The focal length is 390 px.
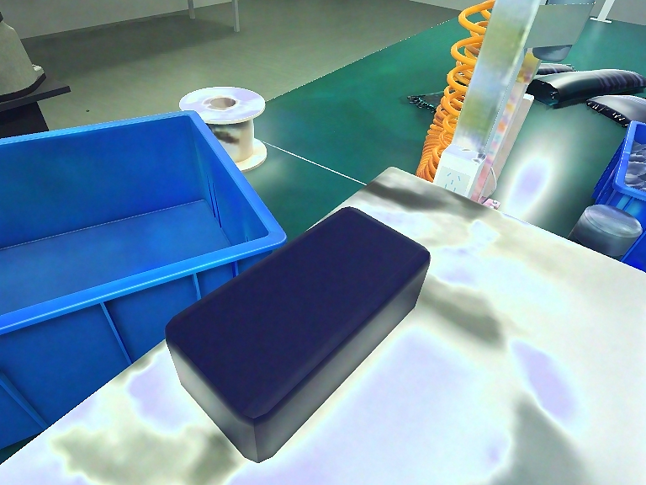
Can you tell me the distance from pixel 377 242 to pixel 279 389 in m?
0.069

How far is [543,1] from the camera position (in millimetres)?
403

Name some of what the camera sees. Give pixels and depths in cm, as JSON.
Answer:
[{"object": "dark power adapter", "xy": [222, 348], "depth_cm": 11.3}]

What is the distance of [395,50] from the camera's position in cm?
149.9

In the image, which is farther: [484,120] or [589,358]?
[484,120]

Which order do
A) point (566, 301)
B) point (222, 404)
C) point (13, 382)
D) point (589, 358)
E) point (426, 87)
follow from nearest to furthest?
point (222, 404)
point (589, 358)
point (566, 301)
point (13, 382)
point (426, 87)

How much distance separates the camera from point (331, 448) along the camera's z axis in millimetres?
122

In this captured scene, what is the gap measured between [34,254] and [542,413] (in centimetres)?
66.7

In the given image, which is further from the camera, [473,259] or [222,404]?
[473,259]

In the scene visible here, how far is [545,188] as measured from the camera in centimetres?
82.3

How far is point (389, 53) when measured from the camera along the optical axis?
4.792 feet

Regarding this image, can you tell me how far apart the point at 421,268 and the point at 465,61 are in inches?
20.16

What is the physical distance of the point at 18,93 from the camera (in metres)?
0.725

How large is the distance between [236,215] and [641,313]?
42.9 cm

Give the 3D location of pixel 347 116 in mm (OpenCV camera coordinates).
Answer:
(65, -331, 1022)

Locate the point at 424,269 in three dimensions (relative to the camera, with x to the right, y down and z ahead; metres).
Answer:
(0.038, 0.010, 0.148)

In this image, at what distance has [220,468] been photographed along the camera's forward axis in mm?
116

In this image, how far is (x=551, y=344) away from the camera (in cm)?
15.7
